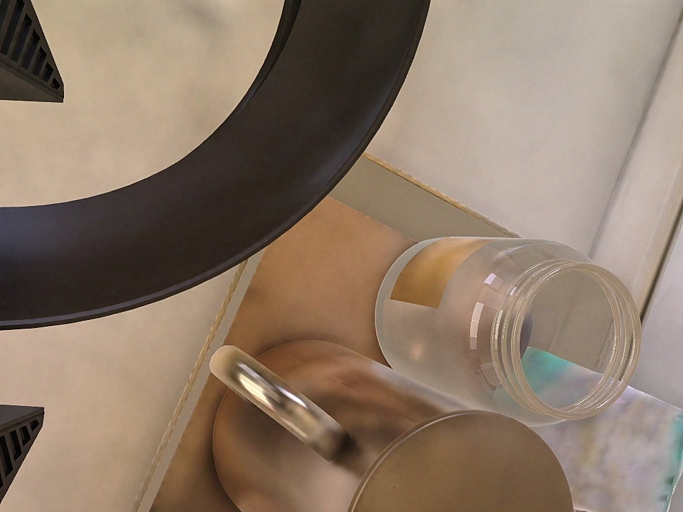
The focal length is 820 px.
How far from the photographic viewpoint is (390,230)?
510 millimetres

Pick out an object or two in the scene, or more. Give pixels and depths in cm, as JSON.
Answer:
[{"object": "clear open jar", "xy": [457, 323], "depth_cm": 41.5}, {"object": "black pot support", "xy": [324, 83], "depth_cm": 24.5}]

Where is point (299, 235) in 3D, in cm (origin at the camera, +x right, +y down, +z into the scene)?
(-2.5, -1.2, 48.7)

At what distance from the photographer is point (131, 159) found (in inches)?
17.79

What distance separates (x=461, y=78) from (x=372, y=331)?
0.17 m

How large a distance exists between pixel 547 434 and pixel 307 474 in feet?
0.59

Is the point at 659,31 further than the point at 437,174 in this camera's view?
Yes

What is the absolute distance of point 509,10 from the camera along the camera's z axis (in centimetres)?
54.2

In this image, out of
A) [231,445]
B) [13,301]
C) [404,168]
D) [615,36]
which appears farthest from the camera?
[615,36]

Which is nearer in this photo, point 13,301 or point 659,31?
point 13,301

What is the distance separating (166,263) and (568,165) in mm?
406

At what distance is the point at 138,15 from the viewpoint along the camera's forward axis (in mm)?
450

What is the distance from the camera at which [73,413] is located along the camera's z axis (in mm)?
445

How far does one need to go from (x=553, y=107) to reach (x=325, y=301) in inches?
8.27

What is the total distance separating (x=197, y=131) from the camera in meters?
0.47

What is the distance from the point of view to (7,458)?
6.92 inches

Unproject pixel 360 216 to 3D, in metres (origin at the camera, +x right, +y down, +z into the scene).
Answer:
(0.012, -0.024, 0.502)

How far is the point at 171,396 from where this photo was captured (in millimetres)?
465
